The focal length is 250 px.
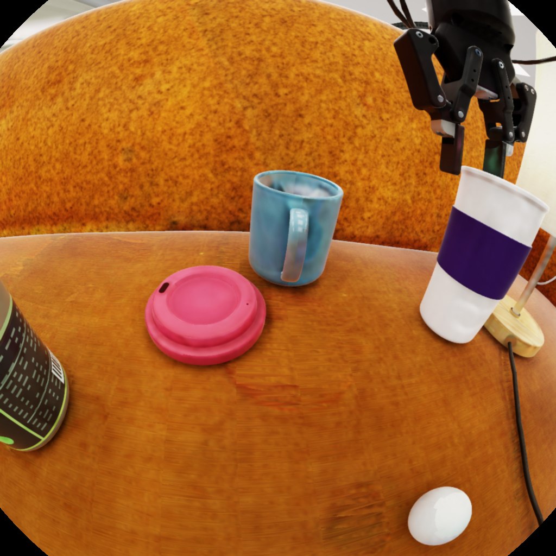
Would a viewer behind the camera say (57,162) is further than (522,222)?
Yes

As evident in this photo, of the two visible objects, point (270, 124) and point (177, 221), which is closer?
point (270, 124)

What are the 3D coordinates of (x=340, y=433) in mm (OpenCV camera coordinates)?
(39, 96, 131)

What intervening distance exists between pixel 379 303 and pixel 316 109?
0.284 metres

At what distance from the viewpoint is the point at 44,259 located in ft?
0.730

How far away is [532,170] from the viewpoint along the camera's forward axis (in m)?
0.137

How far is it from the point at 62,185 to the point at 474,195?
1.757 ft

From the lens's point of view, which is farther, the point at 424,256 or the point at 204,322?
the point at 424,256

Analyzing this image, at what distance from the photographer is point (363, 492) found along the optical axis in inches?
3.93

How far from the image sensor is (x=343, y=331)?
0.199 metres

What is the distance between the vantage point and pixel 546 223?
0.129 metres

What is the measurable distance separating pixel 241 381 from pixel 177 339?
0.050 metres

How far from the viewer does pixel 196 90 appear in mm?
265

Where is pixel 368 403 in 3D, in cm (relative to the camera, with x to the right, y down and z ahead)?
(6.3, 8.6, 14.9)

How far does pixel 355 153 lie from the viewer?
0.341 m

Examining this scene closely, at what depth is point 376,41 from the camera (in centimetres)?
26.7

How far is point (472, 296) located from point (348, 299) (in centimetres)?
11.7
